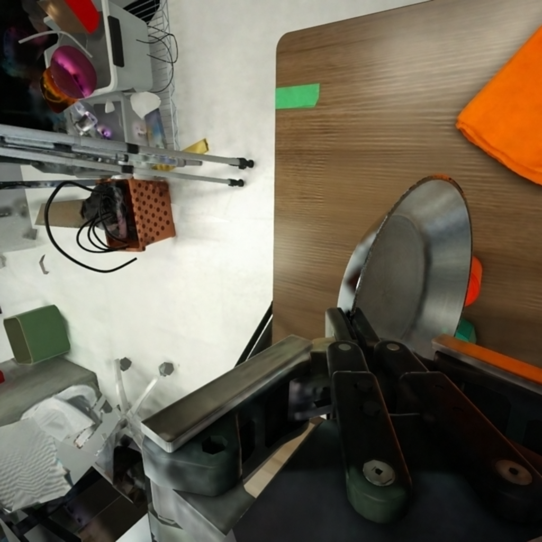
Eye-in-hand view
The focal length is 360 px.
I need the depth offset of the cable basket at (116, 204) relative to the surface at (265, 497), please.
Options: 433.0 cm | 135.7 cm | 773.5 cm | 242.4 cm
135.7 cm
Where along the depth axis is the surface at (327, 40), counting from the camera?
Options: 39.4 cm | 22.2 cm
39.4 cm
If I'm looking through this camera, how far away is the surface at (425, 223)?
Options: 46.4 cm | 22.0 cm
22.0 cm
